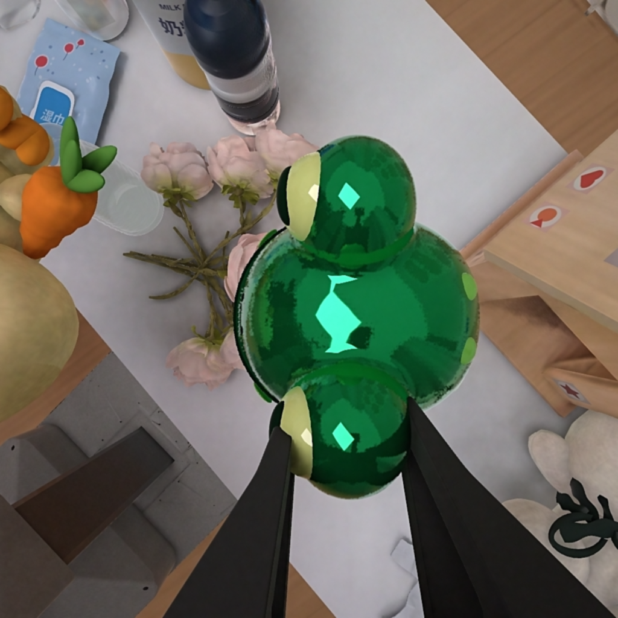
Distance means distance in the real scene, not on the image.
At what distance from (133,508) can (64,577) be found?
0.443 meters

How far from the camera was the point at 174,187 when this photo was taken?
1.398ft

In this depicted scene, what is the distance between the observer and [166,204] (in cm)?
45.2

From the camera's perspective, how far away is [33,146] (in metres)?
0.235

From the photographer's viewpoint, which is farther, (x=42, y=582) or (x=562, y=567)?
(x=42, y=582)

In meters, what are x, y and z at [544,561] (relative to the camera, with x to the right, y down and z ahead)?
(0.044, 0.047, 0.068)

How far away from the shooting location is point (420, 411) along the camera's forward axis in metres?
0.112

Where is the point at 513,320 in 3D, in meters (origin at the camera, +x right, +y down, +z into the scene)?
(0.248, 0.014, 0.444)

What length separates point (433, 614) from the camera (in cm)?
9.7

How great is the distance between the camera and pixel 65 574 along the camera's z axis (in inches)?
19.77

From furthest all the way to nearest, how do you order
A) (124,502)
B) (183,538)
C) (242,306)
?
(183,538) → (124,502) → (242,306)

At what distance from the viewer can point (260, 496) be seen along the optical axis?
0.085 metres

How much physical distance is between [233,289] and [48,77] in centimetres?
37.2

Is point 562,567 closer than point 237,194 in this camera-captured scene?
Yes

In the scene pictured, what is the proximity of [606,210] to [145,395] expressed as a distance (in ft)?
3.130

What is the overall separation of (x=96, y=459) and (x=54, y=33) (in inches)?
27.84

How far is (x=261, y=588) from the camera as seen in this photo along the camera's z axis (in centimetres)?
6.6
